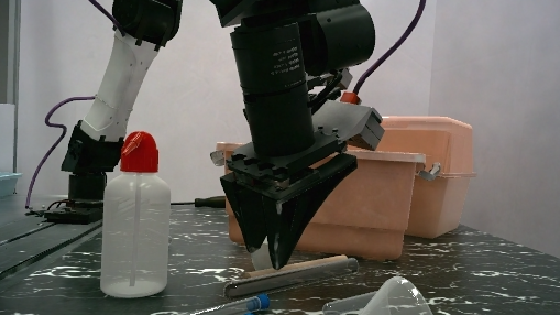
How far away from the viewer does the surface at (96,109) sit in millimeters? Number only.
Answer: 792
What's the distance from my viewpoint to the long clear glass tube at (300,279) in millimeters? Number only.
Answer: 445
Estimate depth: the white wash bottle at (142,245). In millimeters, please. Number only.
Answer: 397
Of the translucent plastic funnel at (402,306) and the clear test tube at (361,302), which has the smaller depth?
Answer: translucent plastic funnel
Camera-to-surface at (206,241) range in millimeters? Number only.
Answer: 654
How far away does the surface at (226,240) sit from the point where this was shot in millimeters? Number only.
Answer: 668
